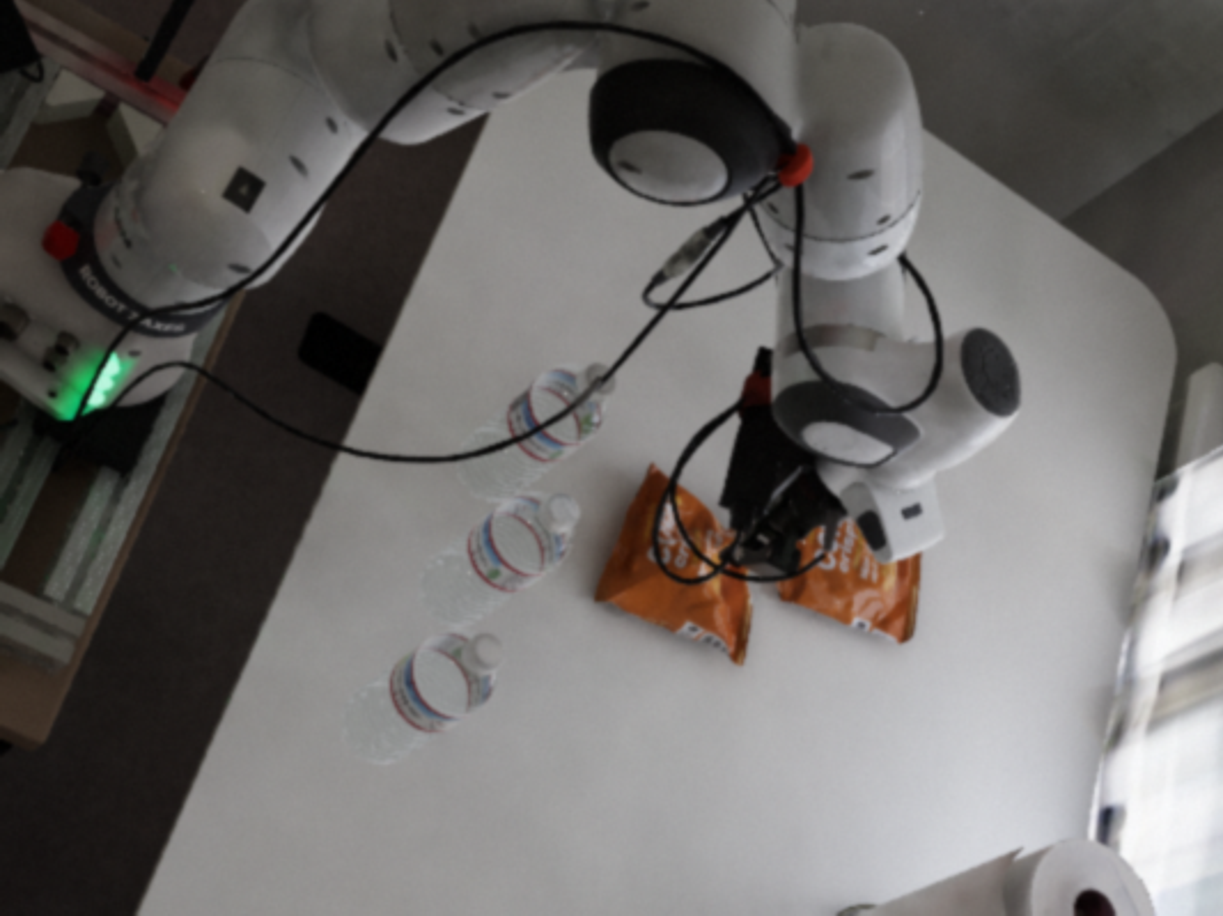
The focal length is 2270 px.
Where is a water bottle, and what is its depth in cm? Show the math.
Position in the image: (377, 712)
Opposite edges: (394, 663), (440, 733)
Span in pixels = sqrt((440 - 394)^2 + (733 - 663)^2) = 84 px
Actual span ≈ 6.2 cm
Distance = focal length * actual span / span in pixels = 2270 * 6.2 / 84 = 167.5 cm
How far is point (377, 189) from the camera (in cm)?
289.4
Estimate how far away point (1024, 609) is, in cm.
219.7
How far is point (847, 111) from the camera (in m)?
1.338
